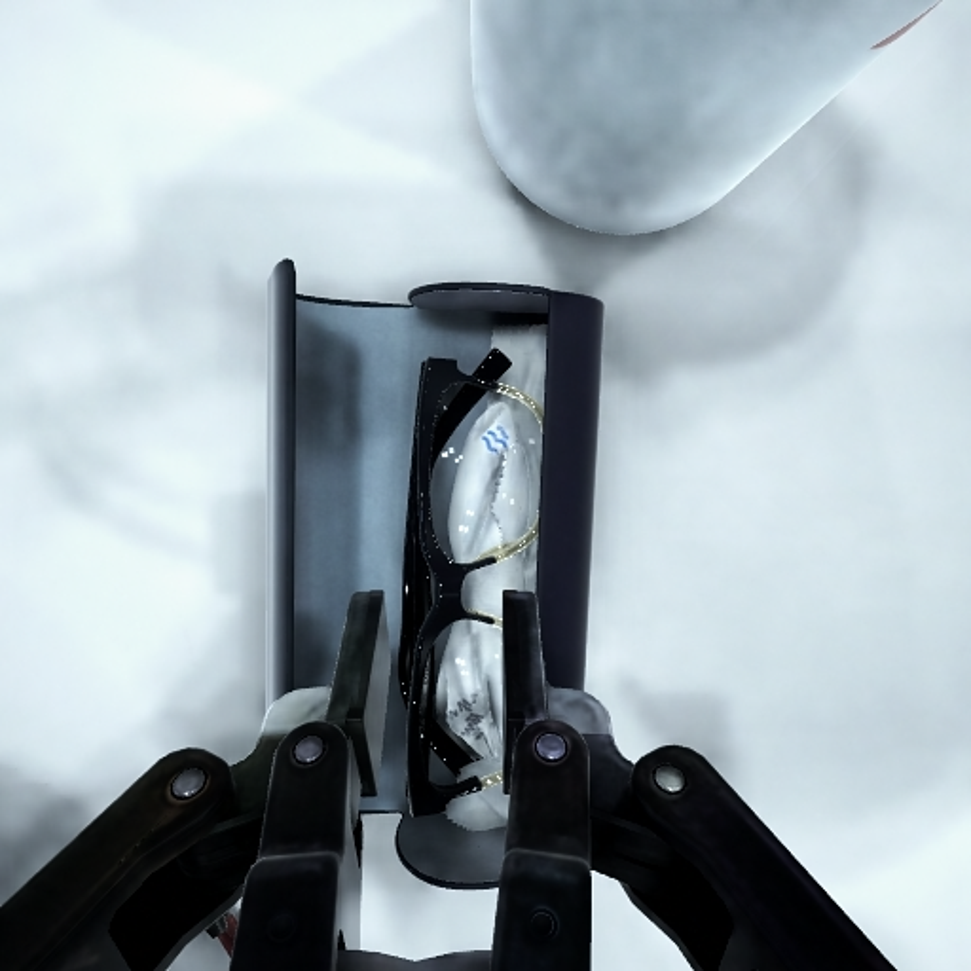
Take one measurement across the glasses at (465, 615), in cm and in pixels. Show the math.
Actual span ≈ 12.9 cm
Edge pixels: (453, 798), (483, 360)
Span in pixels = sqrt((483 - 453)^2 + (798 - 360)^2) = 439 px
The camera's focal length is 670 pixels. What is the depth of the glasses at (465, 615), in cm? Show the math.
Depth = focal length * actual span / span in pixels = 670 * 12.9 / 439 = 19.7 cm
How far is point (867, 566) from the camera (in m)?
0.215
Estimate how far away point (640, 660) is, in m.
0.218
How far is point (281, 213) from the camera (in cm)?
20.3
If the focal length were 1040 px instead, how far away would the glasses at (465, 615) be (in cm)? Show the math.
Depth = focal length * actual span / span in pixels = 1040 * 12.9 / 439 = 30.6 cm
